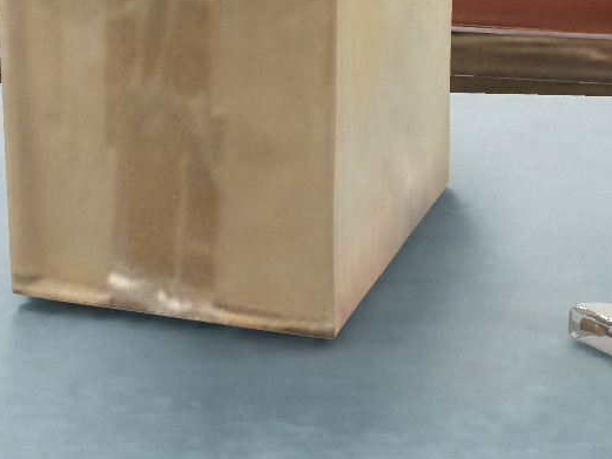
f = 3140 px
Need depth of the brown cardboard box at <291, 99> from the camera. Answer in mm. 1156
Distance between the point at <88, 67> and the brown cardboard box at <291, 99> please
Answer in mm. 79
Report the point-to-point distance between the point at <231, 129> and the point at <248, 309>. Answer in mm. 69
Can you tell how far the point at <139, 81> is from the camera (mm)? 1170
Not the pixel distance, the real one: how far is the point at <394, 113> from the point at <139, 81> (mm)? 130
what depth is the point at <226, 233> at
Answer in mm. 1178
